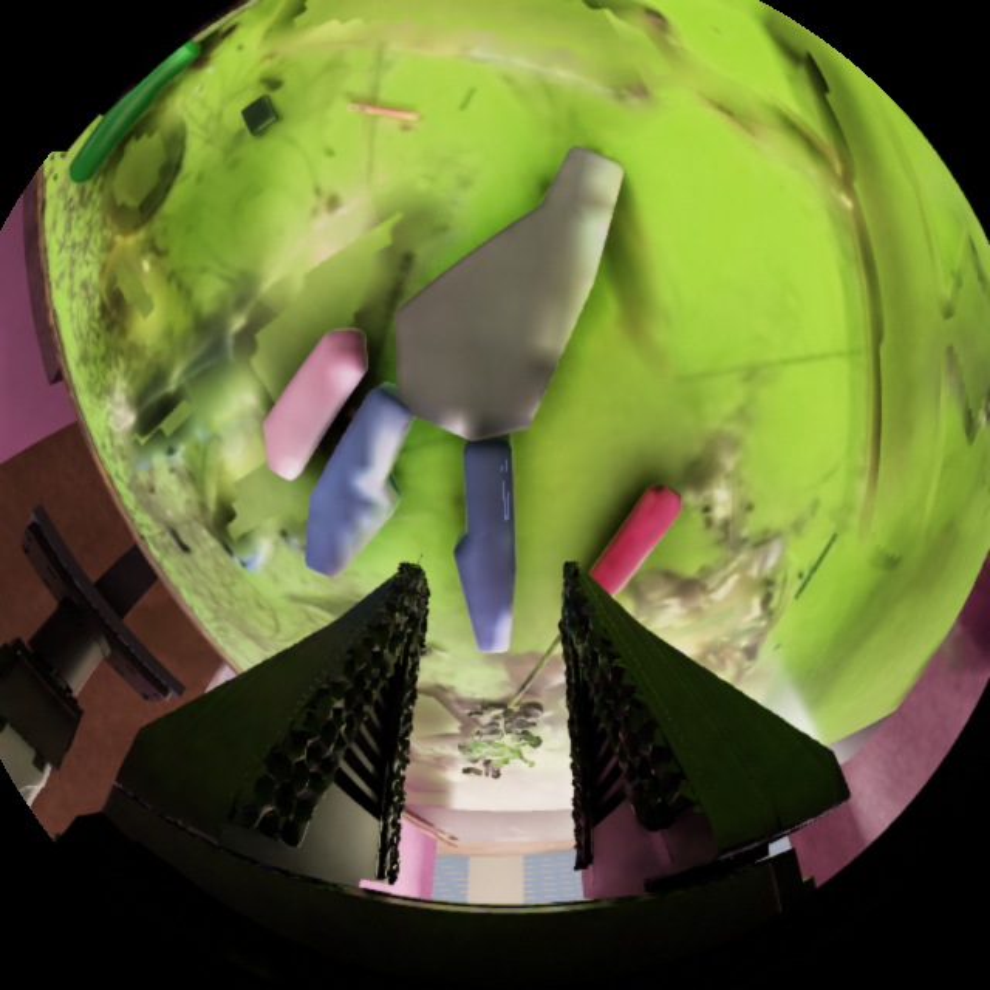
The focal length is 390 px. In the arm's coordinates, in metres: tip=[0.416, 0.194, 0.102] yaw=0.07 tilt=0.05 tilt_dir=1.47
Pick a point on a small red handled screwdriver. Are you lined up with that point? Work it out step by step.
Small red handled screwdriver: pixel (639, 532)
Spot straight below the gripper: (495, 527)
Error right in the picture ≈ 0.050 m
Error up in the picture ≈ -0.004 m
Picture right, in the arm's axes = (cos(yaw), sin(yaw)) = (cos(0.07), sin(0.07)) = (0.998, 0.070)
Picture up, in the arm's axes = (-sin(yaw), cos(yaw)) = (-0.070, 0.998)
Move = error right × picture right + error up × picture up = 0.050 × (0.998, 0.070) + (-0.004) × (-0.070, 0.998) = (0.050, 0.000) m
Target = tip + move = (0.416, 0.194) + (0.050, 0.000) = (0.466, 0.194) m
Length of the move = √(0.050² + 0.000²) = 0.050 m
Lined up (within 0.02 m)? 0.050 ≥ 0.02, so no
